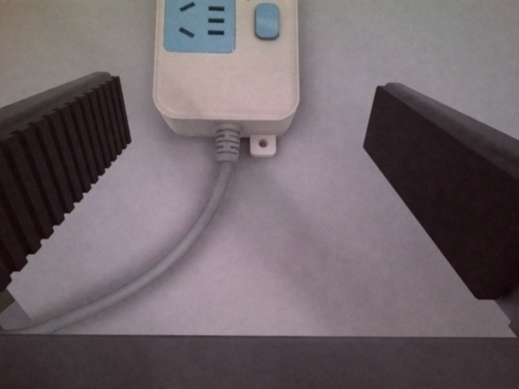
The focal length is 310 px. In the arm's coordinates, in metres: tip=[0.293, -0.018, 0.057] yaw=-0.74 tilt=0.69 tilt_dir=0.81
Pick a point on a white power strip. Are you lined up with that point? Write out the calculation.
White power strip: at (199, 93)
Spot straight below the gripper: (247, 152)
Offset right in the image ≈ -0.024 m
Offset up in the image ≈ 0.020 m
Image right, in the arm's axes = (cos(yaw), sin(yaw)) = (cos(-0.74), sin(-0.74)) = (0.738, -0.674)
Image up, in the arm's axes = (-sin(yaw), cos(yaw)) = (0.674, 0.738)
Move = offset right × image right + offset up × image up = -0.024 × (0.738, -0.674) + 0.020 × (0.674, 0.738) = (-0.004, 0.031) m
Target = tip + move = (0.293, -0.018) + (-0.004, 0.031) = (0.289, 0.013) m
Length of the move = √((-0.004)² + 0.031²) = 0.031 m
Lined up (within 0.02 m)? 0.031 ≥ 0.02, so no
